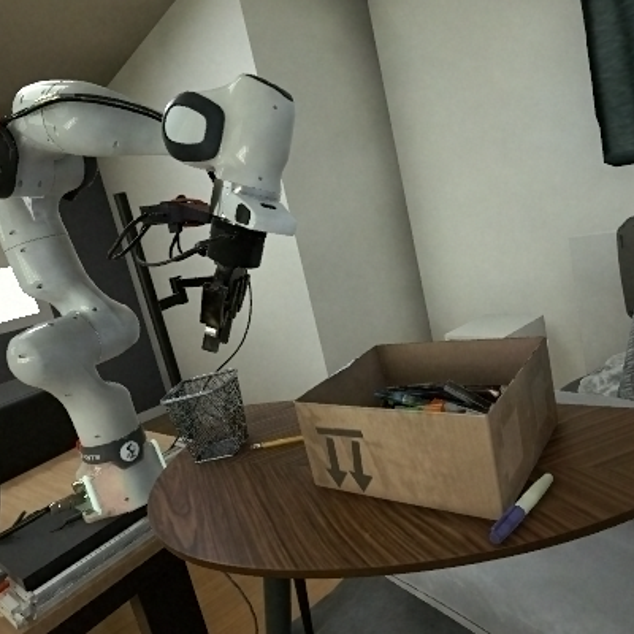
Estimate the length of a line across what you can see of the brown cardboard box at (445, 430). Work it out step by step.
Actual size ≈ 28.6 cm
Edge pixels: (302, 438), (556, 425)
Size in pixels = √((556 − 302)² + (438 − 425)²) = 254 px
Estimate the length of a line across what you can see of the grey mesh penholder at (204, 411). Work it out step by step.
Actual size ≈ 13.4 cm
Edge pixels: (196, 376), (216, 459)
Size in pixels = √((216 − 196)² + (459 − 376)²) = 85 px
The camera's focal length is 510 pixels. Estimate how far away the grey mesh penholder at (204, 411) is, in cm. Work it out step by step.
Distance from the camera = focal length × actual size ÷ size in pixels = 510 × 13.4 ÷ 85 = 80.4 cm
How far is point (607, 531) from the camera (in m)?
0.856
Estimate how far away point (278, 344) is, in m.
2.650
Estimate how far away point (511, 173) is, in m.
2.217
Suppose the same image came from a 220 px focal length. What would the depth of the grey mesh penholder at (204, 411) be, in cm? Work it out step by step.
Distance from the camera = focal length × actual size ÷ size in pixels = 220 × 13.4 ÷ 85 = 34.7 cm
